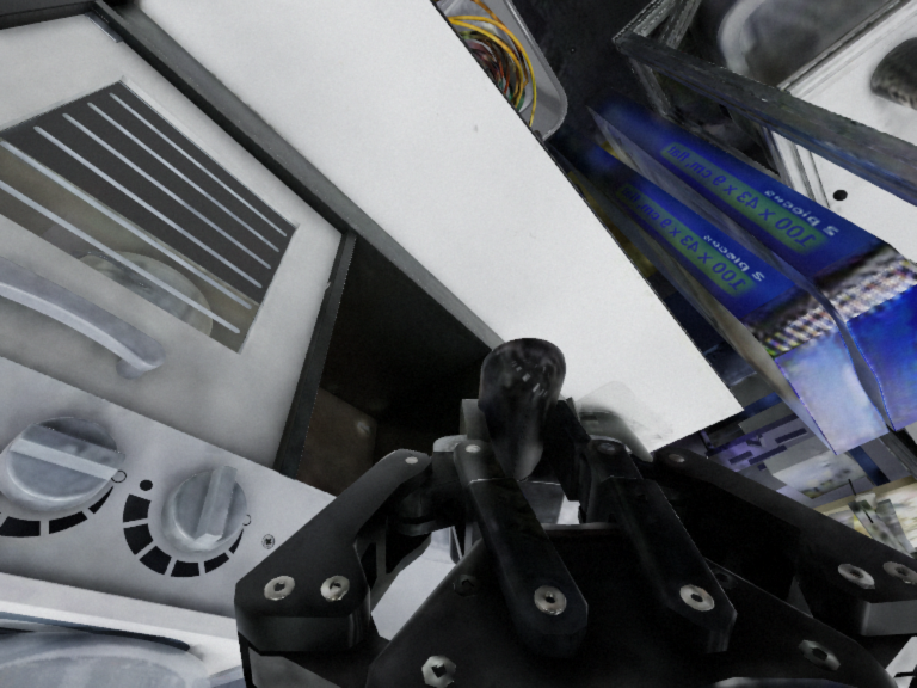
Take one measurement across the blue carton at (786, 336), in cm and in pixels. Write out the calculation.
Actual span ≈ 80.5 cm
Edges: (612, 155), (881, 435)
Span in pixels = sqrt((881 - 612)^2 + (435 - 155)^2) = 388 px
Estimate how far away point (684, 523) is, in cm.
12.9
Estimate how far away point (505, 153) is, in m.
0.565
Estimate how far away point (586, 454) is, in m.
0.128
